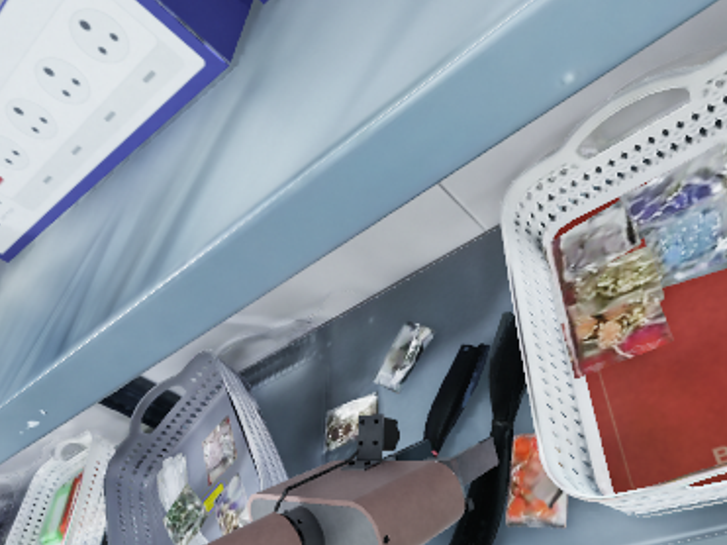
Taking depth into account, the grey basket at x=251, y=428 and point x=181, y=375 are 0.195 metres apart.
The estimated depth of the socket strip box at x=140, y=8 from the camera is 0.307 metres.
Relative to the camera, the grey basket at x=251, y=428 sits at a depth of 0.748 metres.
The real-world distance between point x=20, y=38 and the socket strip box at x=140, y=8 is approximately 0.074 metres.
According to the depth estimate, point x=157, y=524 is 0.852 metres from the camera.
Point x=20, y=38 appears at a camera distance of 0.327 metres.
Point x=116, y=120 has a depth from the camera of 0.366 metres.
